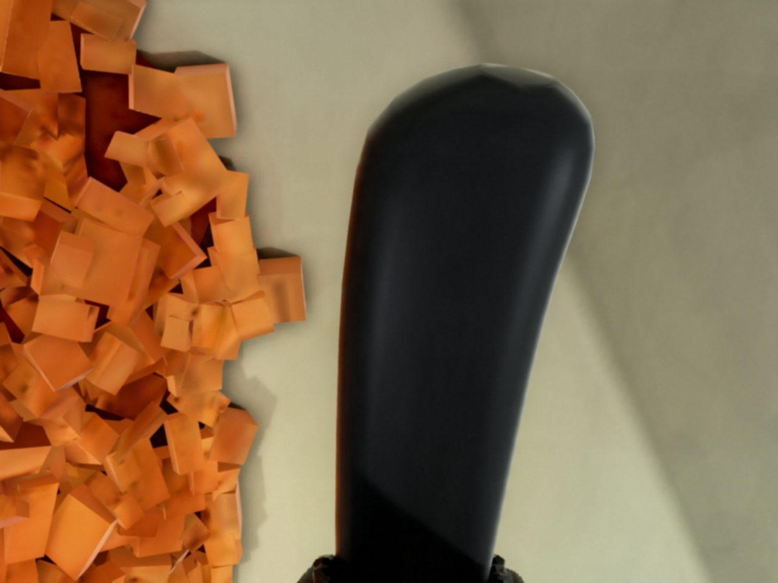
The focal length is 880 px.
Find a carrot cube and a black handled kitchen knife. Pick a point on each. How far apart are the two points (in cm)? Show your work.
Carrot cube: pixel (209, 110), depth: about 12.1 cm
Black handled kitchen knife: pixel (465, 215), depth: about 6.4 cm
Difference across the image: about 3.6 cm
Depth difference = 12.1 - 6.4 = 5.7 cm
Straight-line distance = sqrt(difference across the image^2 + depth difference^2) = sqrt(3.6^2 + 5.7^2) = 6.7 cm
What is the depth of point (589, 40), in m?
0.128
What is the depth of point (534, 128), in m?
0.062
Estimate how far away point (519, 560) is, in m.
0.173
